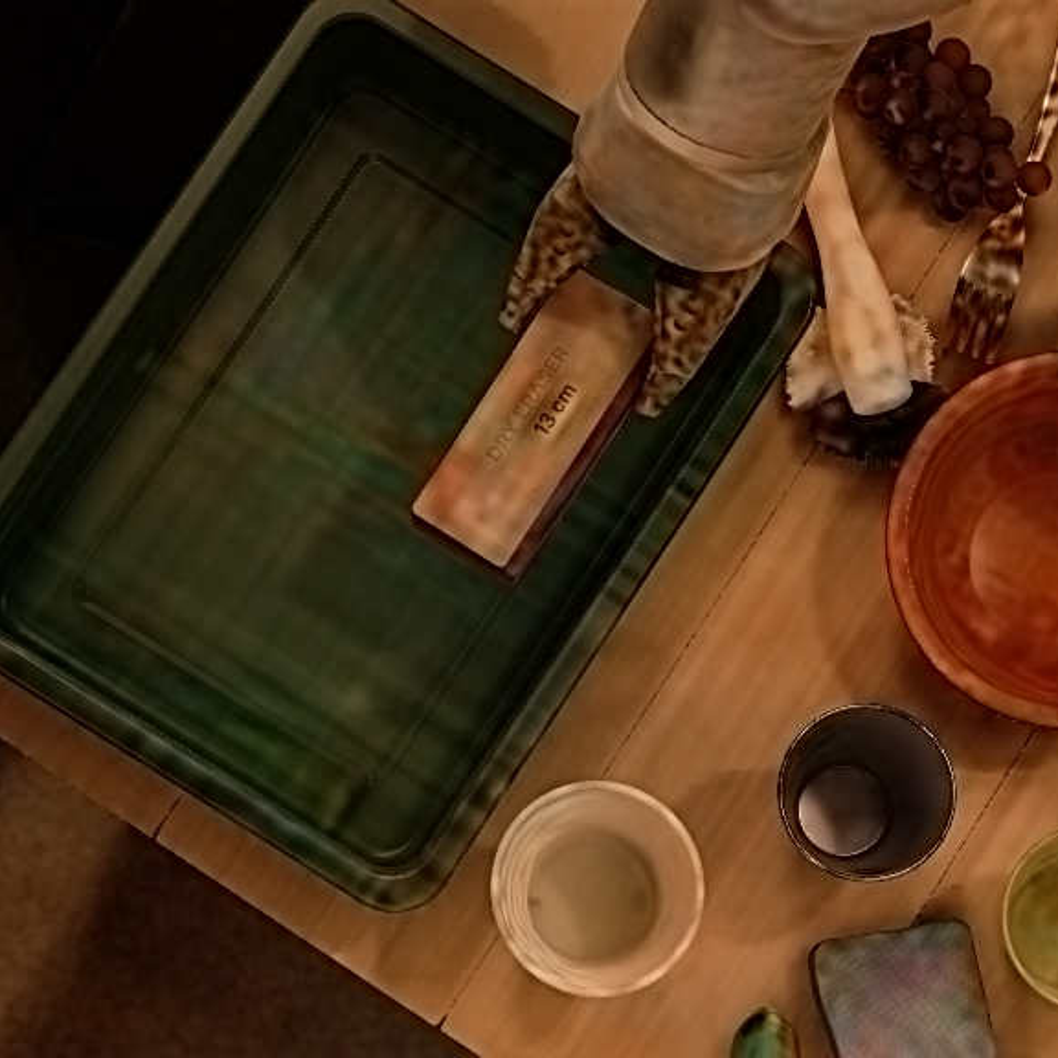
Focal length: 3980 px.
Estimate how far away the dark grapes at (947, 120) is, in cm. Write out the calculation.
Actual span ≈ 5.2 cm
Edge pixels: (897, 156), (987, 93)
Span in the image = √((987 − 897)² + (156 − 93)²) = 110 px
Distance from the camera = focal length × actual span / span in the image = 3980 × 5.2 / 110 = 188.1 cm
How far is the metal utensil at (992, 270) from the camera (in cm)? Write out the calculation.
Actual span ≈ 2.6 cm
Edge pixels: (965, 262), (1019, 279)
Span in the image = √((1019 − 965)² + (279 − 262)²) = 57 px
Distance from the camera = focal length × actual span / span in the image = 3980 × 2.6 / 57 = 181.5 cm
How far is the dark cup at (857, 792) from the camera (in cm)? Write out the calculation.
Actual span ≈ 7.6 cm
Edge pixels: (776, 792), (956, 792)
Span in the image = 956 − 776 = 180 px
Distance from the camera = focal length × actual span / span in the image = 3980 × 7.6 / 180 = 168.0 cm
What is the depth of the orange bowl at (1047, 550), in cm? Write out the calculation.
Actual span ≈ 16.5 cm
Edge pixels: (1044, 352), (1044, 726)
Span in the image = 726 − 352 = 374 px
Distance from the camera = focal length × actual span / span in the image = 3980 × 16.5 / 374 = 175.6 cm
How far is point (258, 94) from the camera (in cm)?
175.1
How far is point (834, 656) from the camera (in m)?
1.794
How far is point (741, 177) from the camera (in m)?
1.562
